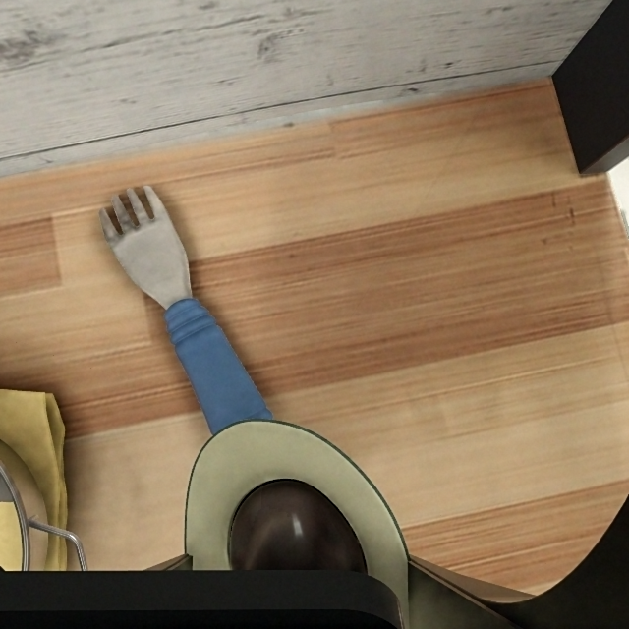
How would the gripper need to translate, in its own coordinates, for its tips to touch the blue-handled utensil at column 213, row 380?
Answer:
My fingers reach the blue-handled utensil at column 213, row 380 once I move 3.1 centimeters to the left, 1.5 centimeters up and 7.2 centimeters forward.
How far are the gripper fingertips from the silver pot at column 31, row 535?
Answer:
Right now, the silver pot at column 31, row 535 is 9.7 centimeters from the gripper tips.
